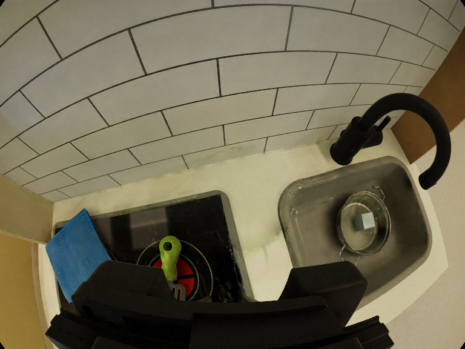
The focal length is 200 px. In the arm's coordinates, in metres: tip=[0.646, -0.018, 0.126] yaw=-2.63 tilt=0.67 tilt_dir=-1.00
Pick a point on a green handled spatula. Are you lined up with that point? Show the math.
Green handled spatula: at (172, 255)
Going straight down, the gripper lands at: (230, 290)
Error right in the image ≈ -0.057 m
Error up in the image ≈ 0.035 m
Image right, in the arm's axes = (cos(yaw), sin(yaw)) = (cos(-2.63), sin(-2.63)) = (-0.872, -0.490)
Image up, in the arm's axes = (-sin(yaw), cos(yaw)) = (0.490, -0.872)
Move = error right · image right + error up · image up = -0.057 · (-0.872, -0.490) + 0.035 · (0.490, -0.872) = (0.067, -0.003) m
Target = tip + move = (0.646, -0.018) + (0.067, -0.003) = (0.713, -0.021) m
Distance to move = √(0.067² + (-0.003)²) = 0.067 m
Lined up (within 0.02 m)? 0.067 ≥ 0.02, so no
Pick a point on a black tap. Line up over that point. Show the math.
Black tap: at (379, 131)
Going straight down, the gripper lands at: (230, 290)
Error right in the image ≈ 0.198 m
Error up in the image ≈ 0.170 m
Image right, in the arm's axes = (cos(yaw), sin(yaw)) = (cos(-2.63), sin(-2.63)) = (-0.872, -0.490)
Image up, in the arm's axes = (-sin(yaw), cos(yaw)) = (0.490, -0.872)
Move = error right · image right + error up · image up = 0.198 · (-0.872, -0.490) + 0.170 · (0.490, -0.872) = (-0.089, -0.245) m
Target = tip + move = (0.646, -0.018) + (-0.089, -0.245) = (0.557, -0.263) m
Distance to move = √((-0.089)² + (-0.245)²) = 0.261 m
Lined up already (within 0.02 m)? 0.261 ≥ 0.02, so no
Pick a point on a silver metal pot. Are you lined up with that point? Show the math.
Silver metal pot: at (352, 206)
Going straight down, the gripper lands at: (230, 290)
Error right in the image ≈ 0.200 m
Error up in the image ≈ 0.103 m
Image right, in the arm's axes = (cos(yaw), sin(yaw)) = (cos(-2.63), sin(-2.63)) = (-0.872, -0.490)
Image up, in the arm's axes = (-sin(yaw), cos(yaw)) = (0.490, -0.872)
Move = error right · image right + error up · image up = 0.200 · (-0.872, -0.490) + 0.103 · (0.490, -0.872) = (-0.124, -0.188) m
Target = tip + move = (0.646, -0.018) + (-0.124, -0.188) = (0.522, -0.206) m
Distance to move = √((-0.124)² + (-0.188)²) = 0.225 m
Lined up (within 0.02 m)? 0.225 ≥ 0.02, so no
